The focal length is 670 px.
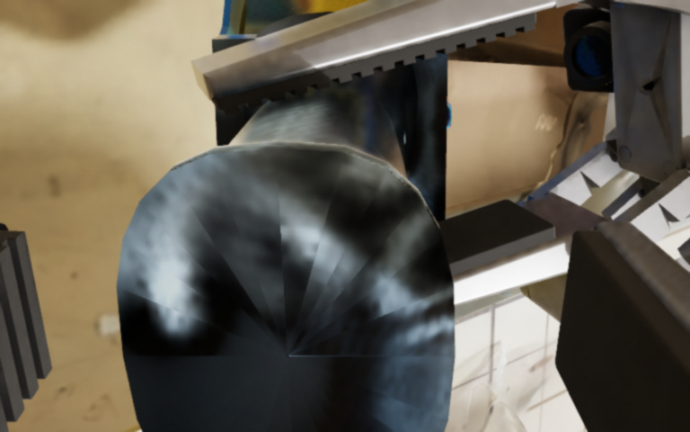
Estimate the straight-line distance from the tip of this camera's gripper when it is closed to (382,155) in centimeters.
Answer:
1.9

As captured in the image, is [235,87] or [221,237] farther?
[235,87]

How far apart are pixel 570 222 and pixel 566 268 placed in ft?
0.035

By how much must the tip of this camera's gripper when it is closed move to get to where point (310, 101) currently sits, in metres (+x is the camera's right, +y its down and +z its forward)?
(-0.001, -0.028, 0.024)

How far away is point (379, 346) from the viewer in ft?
0.255

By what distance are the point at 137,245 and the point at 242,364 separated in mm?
18

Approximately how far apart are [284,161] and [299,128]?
2.9 centimetres

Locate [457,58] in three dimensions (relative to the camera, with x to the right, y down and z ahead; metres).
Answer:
(0.082, -0.113, 0.485)

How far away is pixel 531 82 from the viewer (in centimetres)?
55.6

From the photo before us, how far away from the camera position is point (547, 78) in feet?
1.848

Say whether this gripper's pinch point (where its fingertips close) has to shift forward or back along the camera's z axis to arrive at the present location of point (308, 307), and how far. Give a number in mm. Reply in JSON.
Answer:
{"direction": "back", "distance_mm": 19}

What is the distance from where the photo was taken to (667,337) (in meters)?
0.060

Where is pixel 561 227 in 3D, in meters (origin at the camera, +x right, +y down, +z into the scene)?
(0.048, 0.003, 0.150)

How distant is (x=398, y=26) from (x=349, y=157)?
0.057m

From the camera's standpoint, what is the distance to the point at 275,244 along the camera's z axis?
0.073 m

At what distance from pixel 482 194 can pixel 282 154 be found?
0.515m

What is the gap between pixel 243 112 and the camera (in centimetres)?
17.4

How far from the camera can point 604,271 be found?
0.073 m

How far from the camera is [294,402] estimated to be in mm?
81

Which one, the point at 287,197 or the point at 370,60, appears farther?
the point at 370,60

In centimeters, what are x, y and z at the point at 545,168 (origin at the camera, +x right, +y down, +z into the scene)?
(17.9, -4.2, 59.9)

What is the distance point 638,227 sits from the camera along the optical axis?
0.145 metres

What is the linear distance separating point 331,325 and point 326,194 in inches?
0.62

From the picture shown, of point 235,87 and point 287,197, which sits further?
point 235,87

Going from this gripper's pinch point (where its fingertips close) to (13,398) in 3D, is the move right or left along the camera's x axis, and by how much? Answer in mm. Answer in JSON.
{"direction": "left", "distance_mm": 34}
